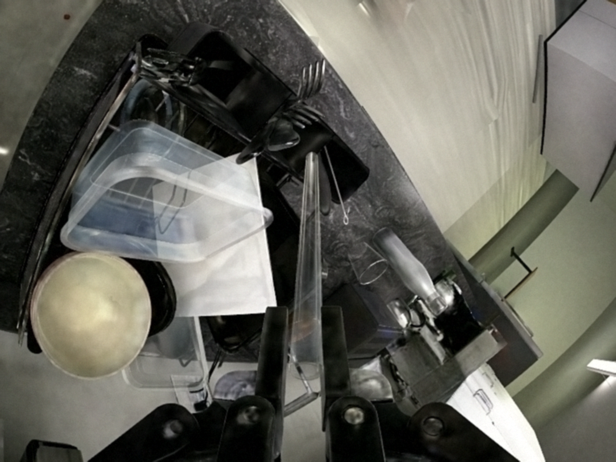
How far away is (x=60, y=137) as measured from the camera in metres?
0.304

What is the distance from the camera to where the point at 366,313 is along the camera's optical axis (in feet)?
2.802

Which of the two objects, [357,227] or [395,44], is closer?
[357,227]

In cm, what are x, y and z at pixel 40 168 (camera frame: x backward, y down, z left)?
(-31.1, -8.3, 35.7)

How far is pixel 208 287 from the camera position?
36.2 centimetres

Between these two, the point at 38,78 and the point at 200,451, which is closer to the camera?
the point at 200,451

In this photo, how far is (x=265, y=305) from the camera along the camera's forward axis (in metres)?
0.333

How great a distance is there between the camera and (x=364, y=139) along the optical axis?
560 mm

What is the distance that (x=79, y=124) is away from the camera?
12.13 inches

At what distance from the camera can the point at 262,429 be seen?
2.43 inches

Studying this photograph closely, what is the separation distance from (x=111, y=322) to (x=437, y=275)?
130.4 cm

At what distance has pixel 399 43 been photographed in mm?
1386

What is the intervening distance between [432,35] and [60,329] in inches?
75.59

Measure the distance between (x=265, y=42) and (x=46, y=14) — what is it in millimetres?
346

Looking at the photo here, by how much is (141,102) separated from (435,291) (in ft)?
2.251

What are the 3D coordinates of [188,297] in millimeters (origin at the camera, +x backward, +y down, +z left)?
(-373, 84, 150)

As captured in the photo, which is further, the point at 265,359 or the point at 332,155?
the point at 332,155
